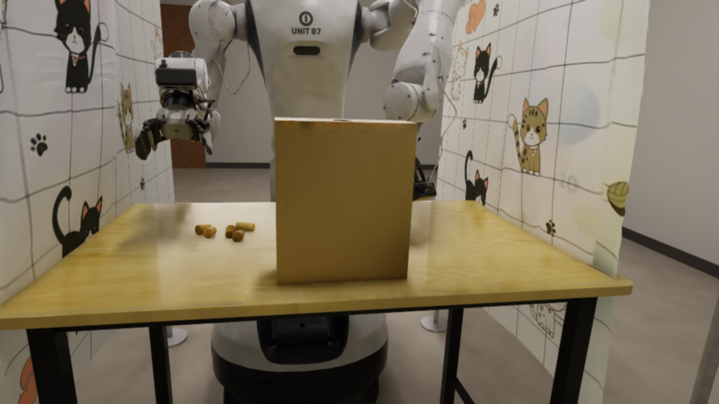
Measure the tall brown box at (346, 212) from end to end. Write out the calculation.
Actual size ~ 27.1 cm
Opposite edges: (346, 119), (346, 281)
Apparent size = 281 - 119 = 162 px
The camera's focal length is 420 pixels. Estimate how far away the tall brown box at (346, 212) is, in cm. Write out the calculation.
Distance from the camera = focal length * actual size / apparent size = 420 * 27.1 / 162 = 70.3 cm
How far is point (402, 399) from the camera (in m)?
1.506
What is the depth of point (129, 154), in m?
1.108
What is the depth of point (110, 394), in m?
1.478
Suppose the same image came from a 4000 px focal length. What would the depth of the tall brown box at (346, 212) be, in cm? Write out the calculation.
Distance from the camera = focal length * actual size / apparent size = 4000 * 27.1 / 162 = 669.1 cm
